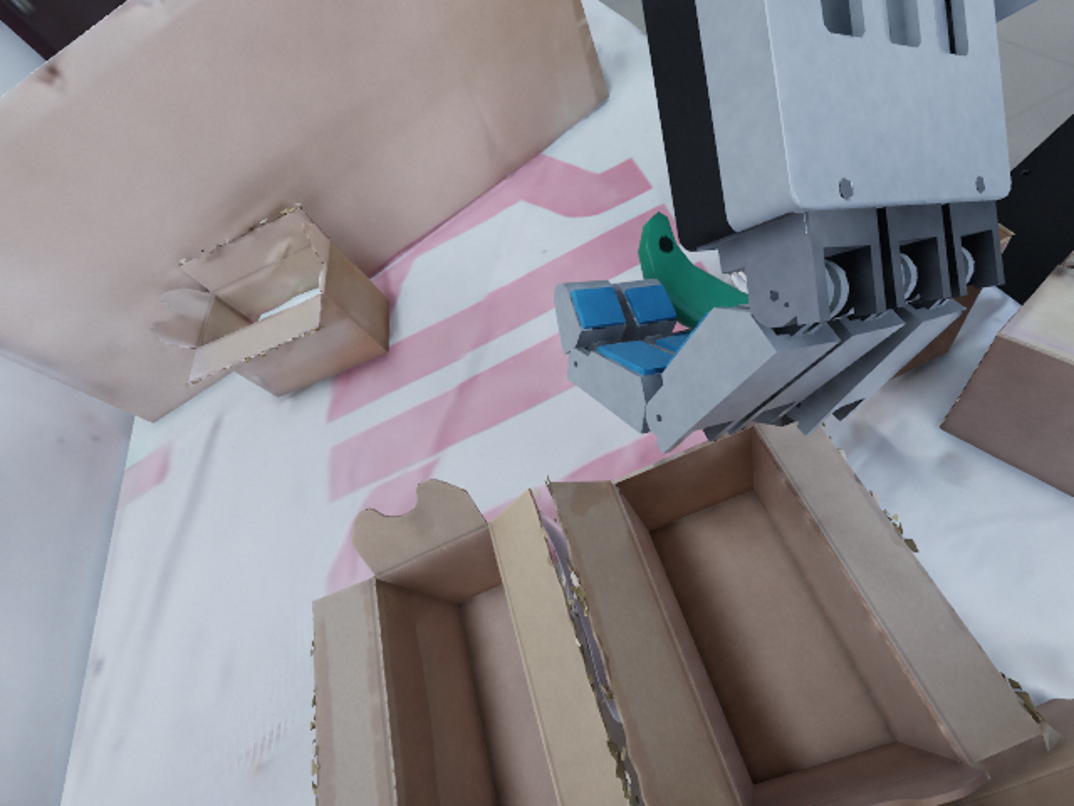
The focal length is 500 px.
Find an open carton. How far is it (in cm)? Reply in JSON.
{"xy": [247, 350], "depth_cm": 63.9}
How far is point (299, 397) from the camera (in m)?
0.78
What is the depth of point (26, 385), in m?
0.78
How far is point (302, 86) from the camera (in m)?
0.63
